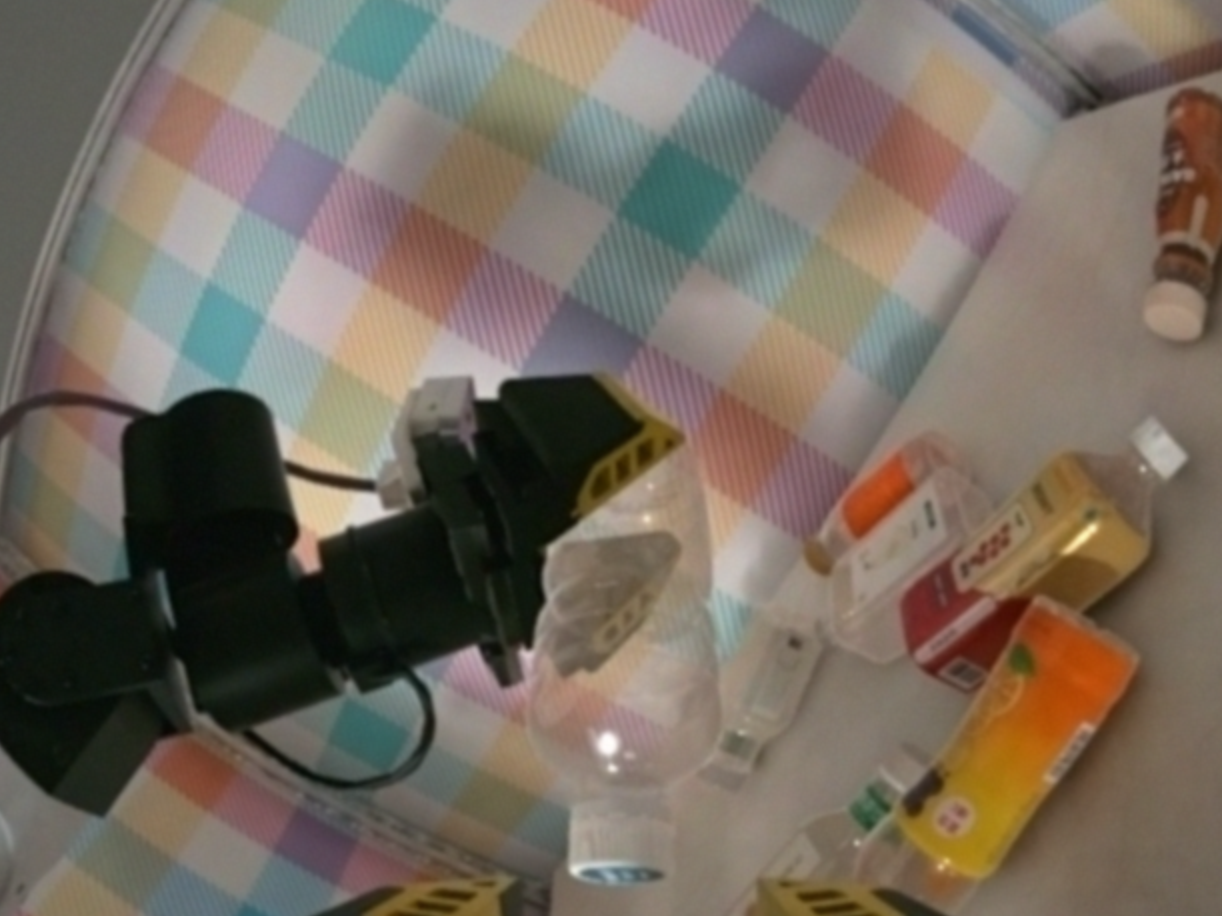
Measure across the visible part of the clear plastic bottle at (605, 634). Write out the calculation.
Physical span ≈ 5.9 cm
Edges: (536, 634), (717, 634)
Span in pixels = 717 - 536 = 181 px
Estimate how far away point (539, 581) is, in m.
0.279
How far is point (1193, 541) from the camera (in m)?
0.252
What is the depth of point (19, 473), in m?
0.603
